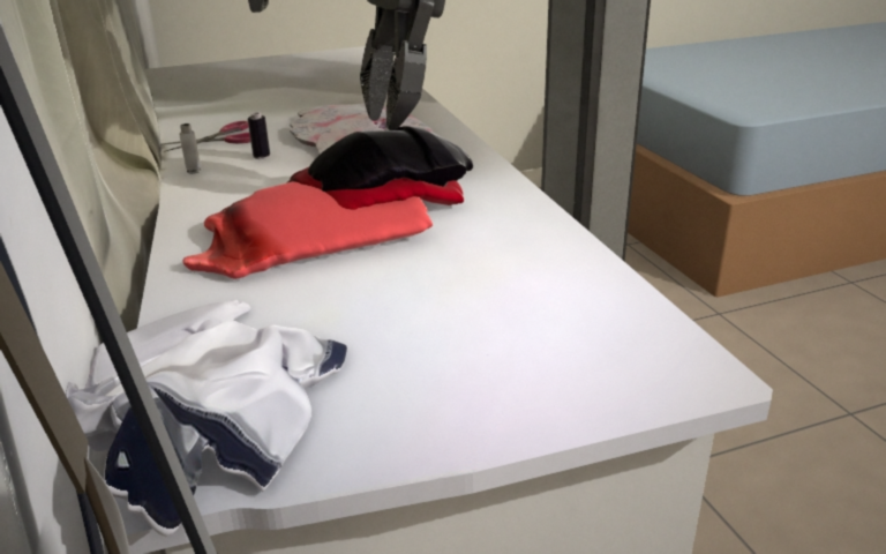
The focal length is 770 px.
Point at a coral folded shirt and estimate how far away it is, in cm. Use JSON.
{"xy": [302, 221], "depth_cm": 78.4}
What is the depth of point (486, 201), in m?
0.887
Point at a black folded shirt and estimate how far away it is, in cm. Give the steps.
Pixel: (436, 162)
Edges: (313, 160), (467, 154)
Span in pixels = √((467 − 313)² + (160 − 154)²) = 154 px
True span ≈ 17.7 cm
Distance from the camera = focal length × true span / span in pixels = 770 × 17.7 / 154 = 88.5 cm
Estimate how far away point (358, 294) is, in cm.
70.5
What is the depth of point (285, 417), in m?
0.531
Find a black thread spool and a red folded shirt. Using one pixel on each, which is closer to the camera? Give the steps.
Black thread spool: at (262, 152), depth ≈ 102.2 cm
Red folded shirt: at (432, 192), depth ≈ 83.7 cm
Compare the depths: 83.7 < 102.2
Answer: red folded shirt
